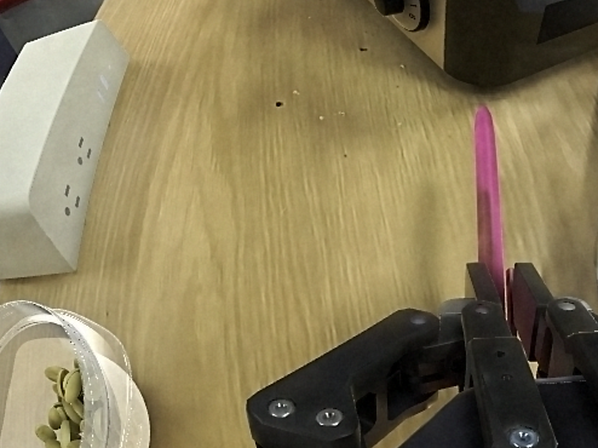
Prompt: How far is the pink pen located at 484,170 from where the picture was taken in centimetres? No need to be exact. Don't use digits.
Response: Eighteen centimetres

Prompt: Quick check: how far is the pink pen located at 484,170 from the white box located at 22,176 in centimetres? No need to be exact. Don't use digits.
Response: Twenty-five centimetres

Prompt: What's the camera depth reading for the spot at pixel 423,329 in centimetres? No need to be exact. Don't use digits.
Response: Eleven centimetres

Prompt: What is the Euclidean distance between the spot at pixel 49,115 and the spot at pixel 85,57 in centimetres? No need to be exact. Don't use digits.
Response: Six centimetres

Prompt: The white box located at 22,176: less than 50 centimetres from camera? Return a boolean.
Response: True

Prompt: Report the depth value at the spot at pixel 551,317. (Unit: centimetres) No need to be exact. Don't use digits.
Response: Eleven centimetres

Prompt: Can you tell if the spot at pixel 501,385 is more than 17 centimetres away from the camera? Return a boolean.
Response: False

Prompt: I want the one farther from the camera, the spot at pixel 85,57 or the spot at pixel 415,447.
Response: The spot at pixel 85,57

